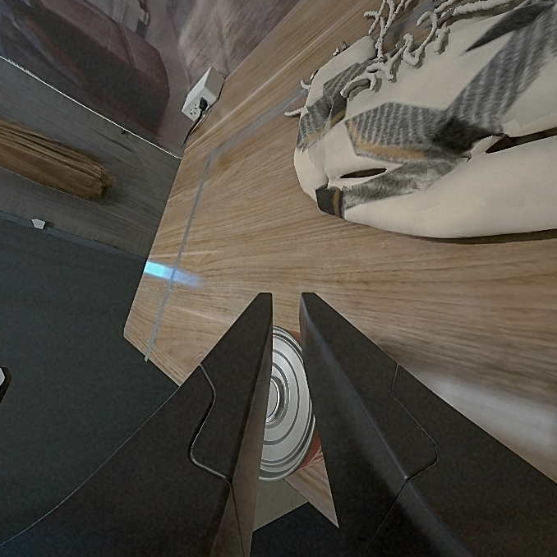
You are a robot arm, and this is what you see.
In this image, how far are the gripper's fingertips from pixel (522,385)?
~0.146m.
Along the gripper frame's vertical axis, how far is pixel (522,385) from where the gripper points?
0.067m down.
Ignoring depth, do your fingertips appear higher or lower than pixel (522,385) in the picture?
Higher.
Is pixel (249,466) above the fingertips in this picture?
No.
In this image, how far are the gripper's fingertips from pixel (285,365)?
~0.055m.
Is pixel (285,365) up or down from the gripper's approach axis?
Down.
